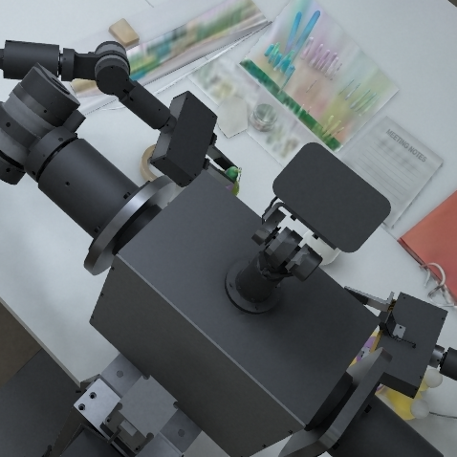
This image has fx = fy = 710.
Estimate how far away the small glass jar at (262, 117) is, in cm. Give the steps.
Physical size ≈ 6.3 cm
Opposite edges: (256, 129), (271, 105)
Size in pixels = √((271 - 256)² + (129 - 105)²) = 28 px
Depth = focal length × physical size / size in pixels = 710 × 6.3 / 28 = 159.8 cm
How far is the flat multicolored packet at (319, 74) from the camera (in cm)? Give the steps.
Physical size ≈ 33.5 cm
Opposite edges: (270, 25), (367, 122)
Size in pixels = √((367 - 270)² + (122 - 25)²) = 137 px
Depth = focal length × physical size / size in pixels = 710 × 33.5 / 137 = 173.6 cm
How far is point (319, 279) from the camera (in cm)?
87.5
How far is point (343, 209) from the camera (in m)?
0.711
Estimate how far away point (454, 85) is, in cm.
179.8
